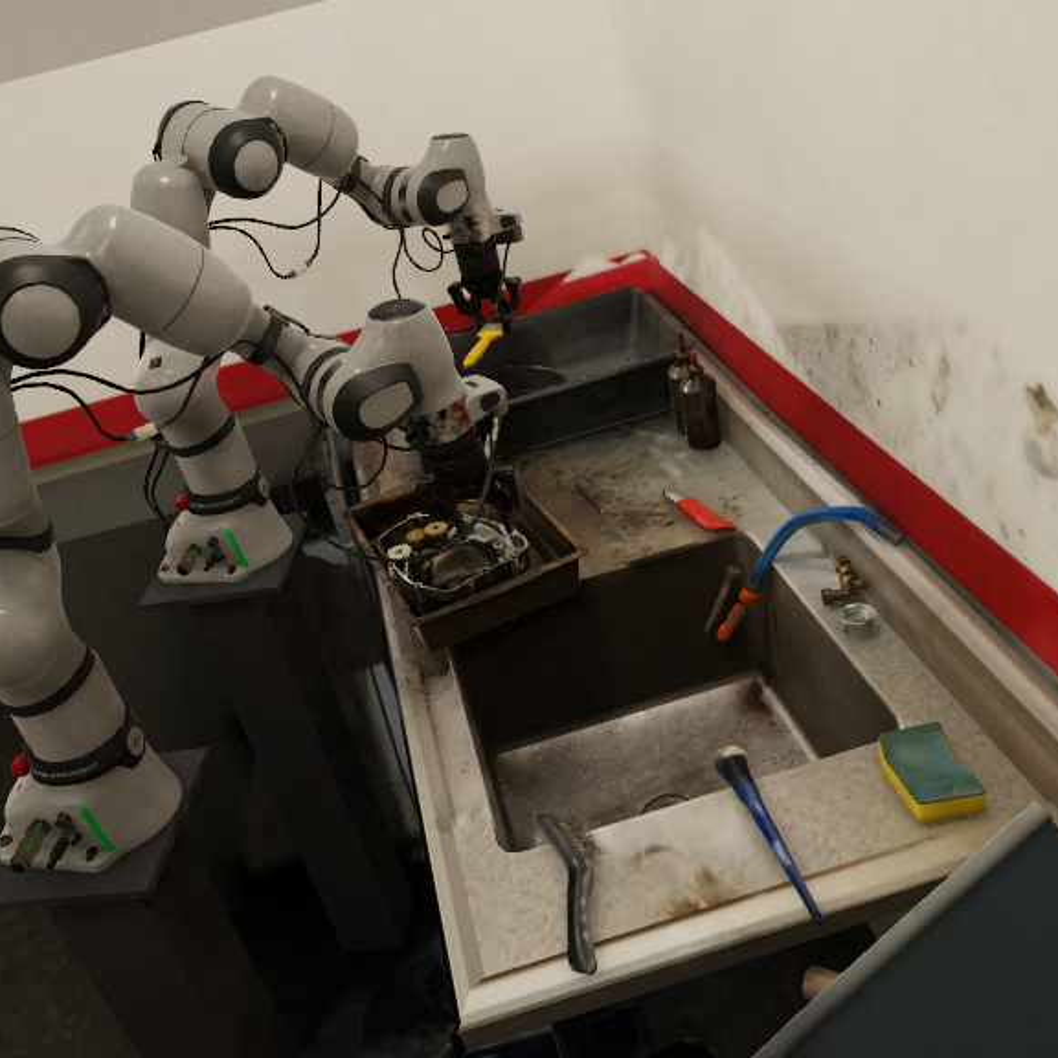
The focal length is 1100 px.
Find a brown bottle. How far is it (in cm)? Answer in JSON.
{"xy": [706, 406], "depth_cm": 188.0}
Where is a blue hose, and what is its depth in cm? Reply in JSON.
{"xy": [884, 528], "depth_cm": 143.4}
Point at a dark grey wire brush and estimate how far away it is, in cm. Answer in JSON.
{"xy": [550, 823], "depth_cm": 126.2}
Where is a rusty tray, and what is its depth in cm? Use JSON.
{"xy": [548, 583], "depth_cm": 162.0}
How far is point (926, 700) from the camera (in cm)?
132.1
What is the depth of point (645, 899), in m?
1.166
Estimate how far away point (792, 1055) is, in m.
0.810
